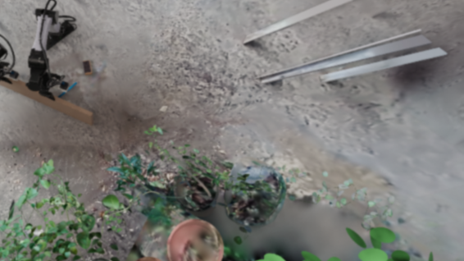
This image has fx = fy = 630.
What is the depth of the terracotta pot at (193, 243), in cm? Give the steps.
Actual size ≈ 23.8 cm
Edge pixels: (167, 243), (223, 243)
Apparent size = 223 − 167 = 56 px
Distance from the camera = focal length × actual size ÷ apparent size = 630 × 23.8 ÷ 56 = 267.8 cm
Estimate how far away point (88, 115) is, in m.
3.05
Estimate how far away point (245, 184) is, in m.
2.77
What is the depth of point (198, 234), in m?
2.67
